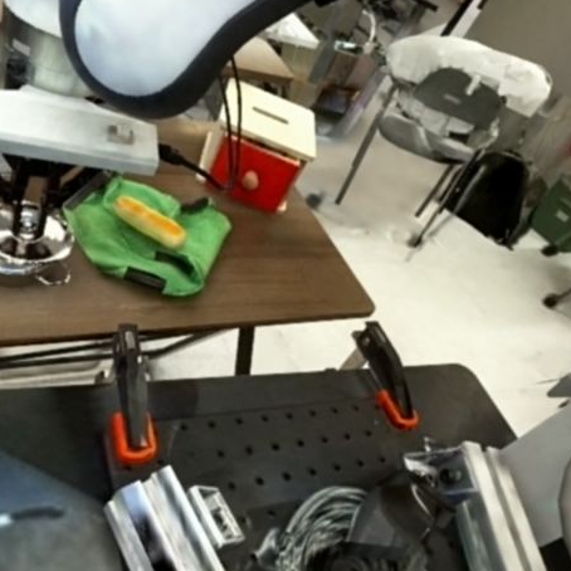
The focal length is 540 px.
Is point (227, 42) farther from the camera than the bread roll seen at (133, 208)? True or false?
False.
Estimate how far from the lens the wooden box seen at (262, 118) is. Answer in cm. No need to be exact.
79 cm.
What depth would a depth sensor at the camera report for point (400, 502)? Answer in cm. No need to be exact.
43 cm.
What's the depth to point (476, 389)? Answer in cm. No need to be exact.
65 cm.
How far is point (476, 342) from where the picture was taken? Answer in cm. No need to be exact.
218 cm.
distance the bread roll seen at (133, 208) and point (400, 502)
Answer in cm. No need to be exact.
44 cm.
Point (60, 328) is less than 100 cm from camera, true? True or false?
True.
